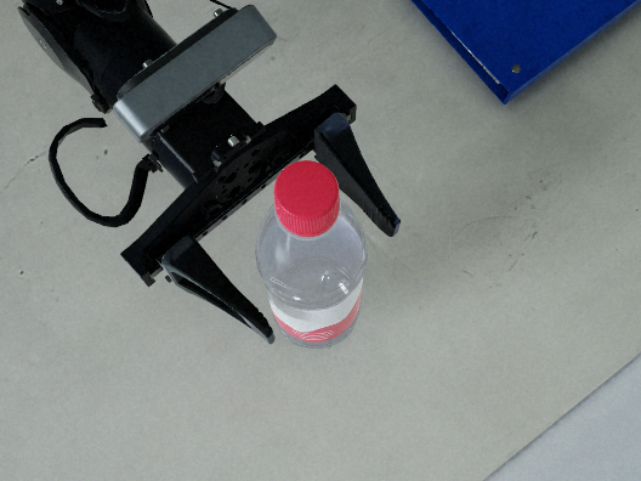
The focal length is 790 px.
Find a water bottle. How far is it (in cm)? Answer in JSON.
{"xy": [327, 254], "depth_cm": 39.5}
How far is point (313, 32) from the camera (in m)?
0.63
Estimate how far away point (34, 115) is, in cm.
59.0
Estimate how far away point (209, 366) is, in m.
0.56
